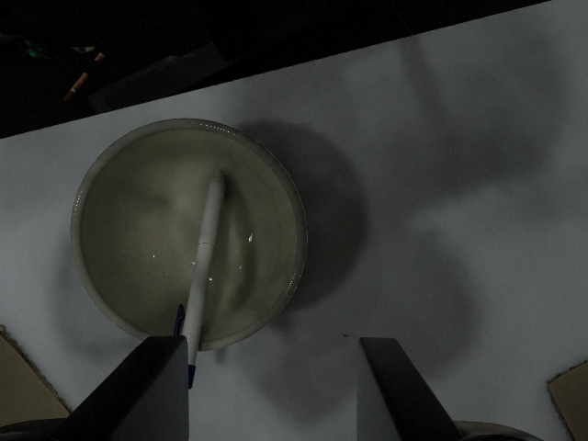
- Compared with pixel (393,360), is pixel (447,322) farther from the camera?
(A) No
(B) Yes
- (B) Yes
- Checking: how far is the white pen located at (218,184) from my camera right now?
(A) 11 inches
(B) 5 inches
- (A) 11 inches
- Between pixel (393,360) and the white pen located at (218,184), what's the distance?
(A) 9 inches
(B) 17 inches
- (A) 9 inches
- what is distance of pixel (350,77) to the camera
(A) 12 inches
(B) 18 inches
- (A) 12 inches
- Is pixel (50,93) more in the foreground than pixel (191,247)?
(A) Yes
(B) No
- (B) No
